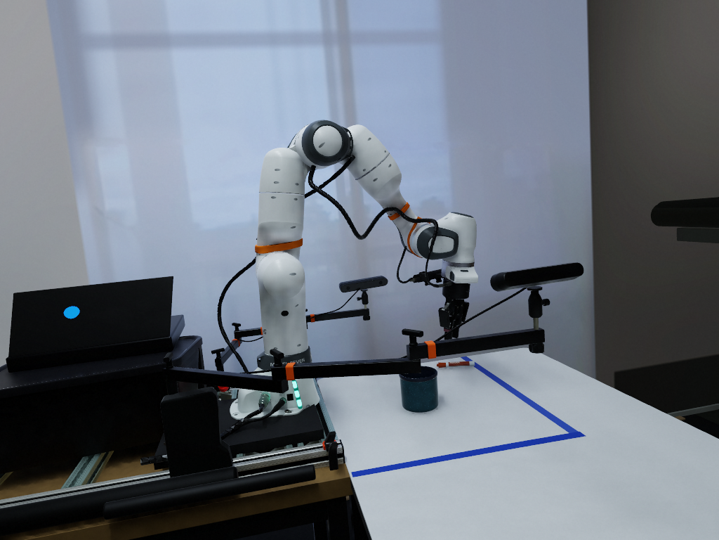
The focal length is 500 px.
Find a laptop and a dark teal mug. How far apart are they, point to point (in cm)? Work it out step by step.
Laptop: pixel (37, 343), depth ≈ 115.7 cm
Dark teal mug: pixel (422, 401), depth ≈ 125.8 cm
Difference in the image plane ≈ 92.4 cm
Depth difference = 125.8 - 115.7 = 10.1 cm
Distance = sqrt(difference in the image plane^2 + depth difference^2) = sqrt(92.4^2 + 10.1^2) = 93.0 cm
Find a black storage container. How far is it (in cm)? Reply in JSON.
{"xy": [181, 349], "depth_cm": 123.5}
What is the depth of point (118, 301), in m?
1.196
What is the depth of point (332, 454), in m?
1.021
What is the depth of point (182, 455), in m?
0.957
